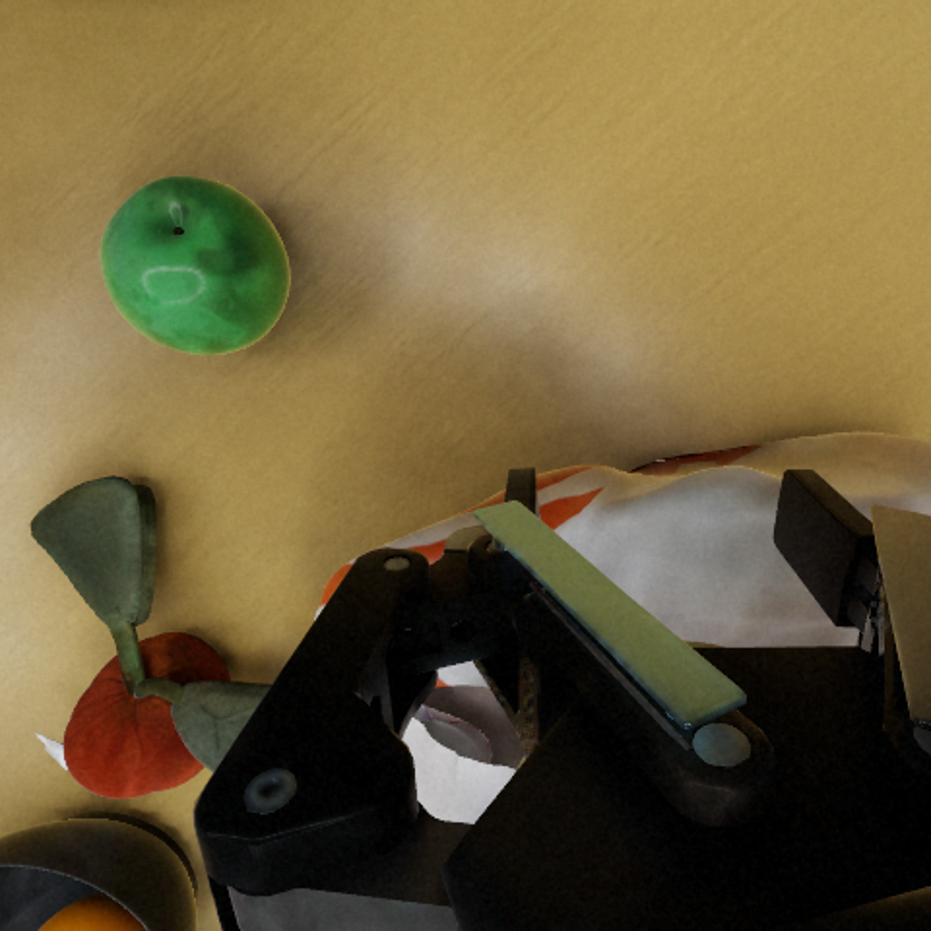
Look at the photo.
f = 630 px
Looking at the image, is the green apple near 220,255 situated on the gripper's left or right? left
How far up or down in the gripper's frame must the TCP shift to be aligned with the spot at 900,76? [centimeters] 13.5 up
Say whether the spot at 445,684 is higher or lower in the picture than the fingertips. lower
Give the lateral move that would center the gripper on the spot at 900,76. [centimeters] 16.6 to the right
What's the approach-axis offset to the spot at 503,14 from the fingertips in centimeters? 24.2
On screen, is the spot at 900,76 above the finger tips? yes
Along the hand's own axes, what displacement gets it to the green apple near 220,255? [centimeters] 16.9 to the left, 5.1 up, 13.5 forward
